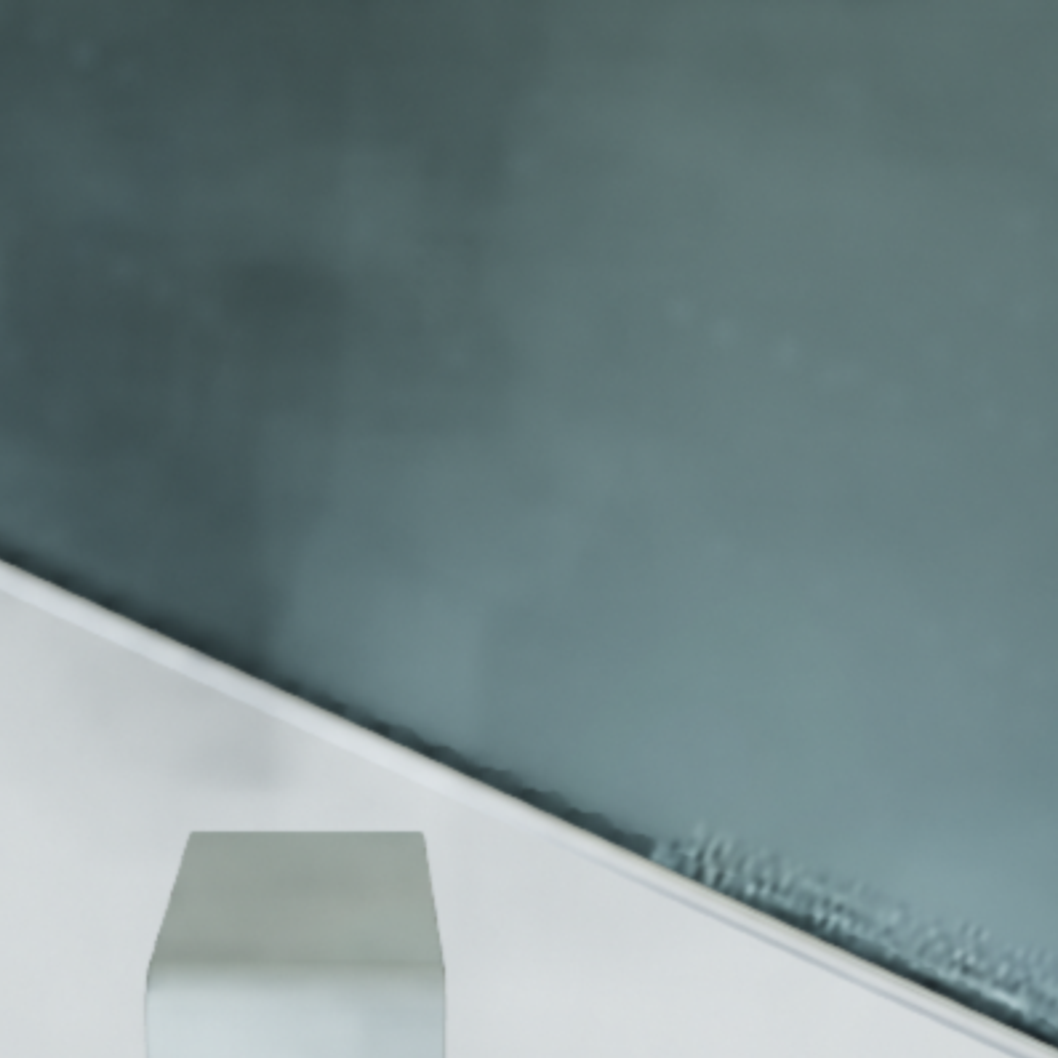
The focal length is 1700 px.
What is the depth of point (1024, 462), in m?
0.193
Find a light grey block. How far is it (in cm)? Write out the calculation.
Position in the image: (321, 1048)
Edges: (147, 1055), (445, 1055)
Size in pixels = 445 - 147 = 298 px
Real size ~ 2.1 cm
Distance from the camera = focal length * real size / size in pixels = 1700 * 2.1 / 298 = 12.0 cm
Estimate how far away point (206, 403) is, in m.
0.198
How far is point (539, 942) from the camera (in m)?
0.201
